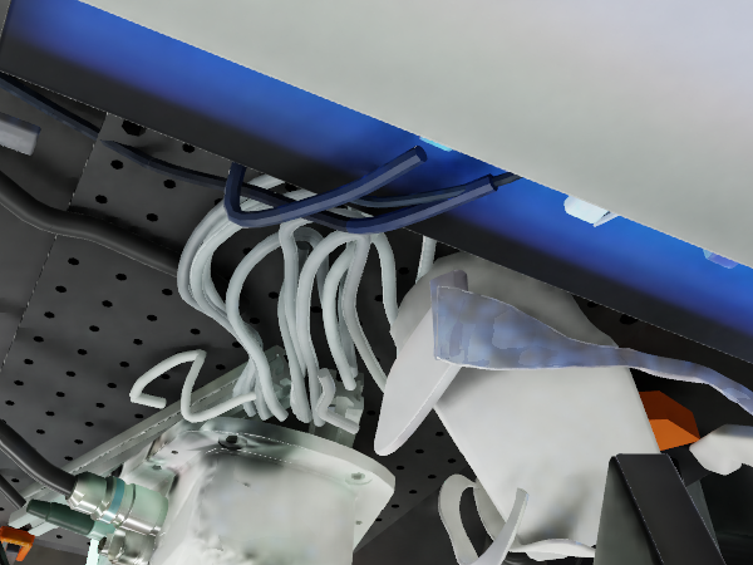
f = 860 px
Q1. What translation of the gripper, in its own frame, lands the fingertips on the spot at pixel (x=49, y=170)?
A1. The fingertips will meet the spot at pixel (x=49, y=170) after a gripper-frame move of 136 mm left, 68 mm down and 295 mm forward.

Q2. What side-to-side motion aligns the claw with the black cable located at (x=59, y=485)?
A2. The side offset from the fingertips to the black cable located at (x=59, y=485) works out to 150 mm left.

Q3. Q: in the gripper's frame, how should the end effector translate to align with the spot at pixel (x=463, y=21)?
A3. To aim the arm at the spot at pixel (x=463, y=21), jog it 33 mm right and 41 mm up.

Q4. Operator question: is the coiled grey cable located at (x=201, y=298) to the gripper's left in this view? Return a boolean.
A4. True

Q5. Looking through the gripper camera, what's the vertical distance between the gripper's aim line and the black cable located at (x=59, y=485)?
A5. The up/down offset of the black cable located at (x=59, y=485) from the tool axis, in the gripper frame, is 246 mm down.

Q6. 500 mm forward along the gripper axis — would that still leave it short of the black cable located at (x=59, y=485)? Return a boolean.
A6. False

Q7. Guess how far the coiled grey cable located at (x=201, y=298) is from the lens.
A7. From where the picture was taken, the coiled grey cable located at (x=201, y=298) is about 423 mm away.

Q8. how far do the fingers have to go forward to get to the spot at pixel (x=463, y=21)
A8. Along the tool axis, the spot at pixel (x=463, y=21) sits beyond the tool tip by 97 mm.

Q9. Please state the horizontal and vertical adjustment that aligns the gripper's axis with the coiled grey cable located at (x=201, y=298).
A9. The sideways and vertical offset from the gripper's axis to the coiled grey cable located at (x=201, y=298) is 65 mm left and 130 mm down.

